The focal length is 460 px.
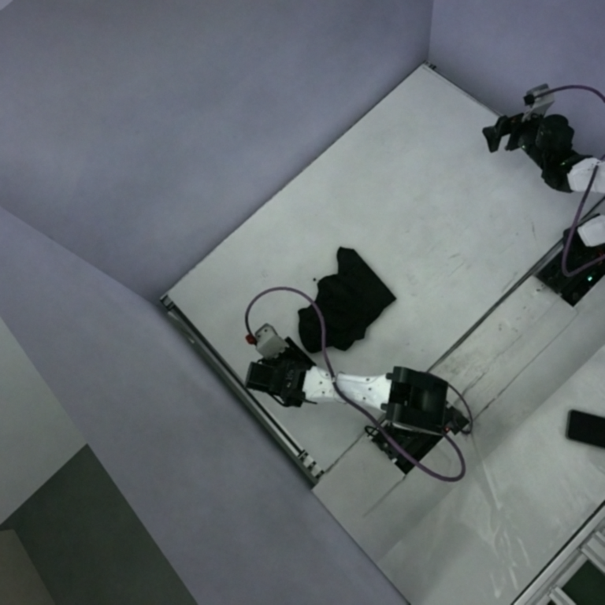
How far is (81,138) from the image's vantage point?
2.931ft

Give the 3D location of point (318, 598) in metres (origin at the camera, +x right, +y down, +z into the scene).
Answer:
(0.021, 0.389, 0.609)

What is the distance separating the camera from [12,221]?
857 mm

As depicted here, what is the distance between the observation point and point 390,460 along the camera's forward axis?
3.783ft

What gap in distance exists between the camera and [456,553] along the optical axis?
1.06m

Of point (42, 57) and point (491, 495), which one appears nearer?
point (42, 57)

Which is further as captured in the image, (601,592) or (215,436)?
(601,592)

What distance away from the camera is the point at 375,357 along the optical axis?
1.25m

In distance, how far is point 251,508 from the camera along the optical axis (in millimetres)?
675

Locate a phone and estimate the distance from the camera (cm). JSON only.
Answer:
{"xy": [583, 430], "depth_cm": 109.2}

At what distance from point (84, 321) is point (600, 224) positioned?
1.07m

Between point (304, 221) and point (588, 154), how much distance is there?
0.85 metres

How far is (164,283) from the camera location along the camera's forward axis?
140.4cm

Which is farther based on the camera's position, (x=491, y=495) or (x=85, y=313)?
(x=491, y=495)

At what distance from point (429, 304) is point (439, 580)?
2.187 feet

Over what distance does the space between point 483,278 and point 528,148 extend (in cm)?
34.6

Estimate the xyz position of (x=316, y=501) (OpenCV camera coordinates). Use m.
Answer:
(0.033, 0.476, 1.108)

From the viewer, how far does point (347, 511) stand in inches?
44.57
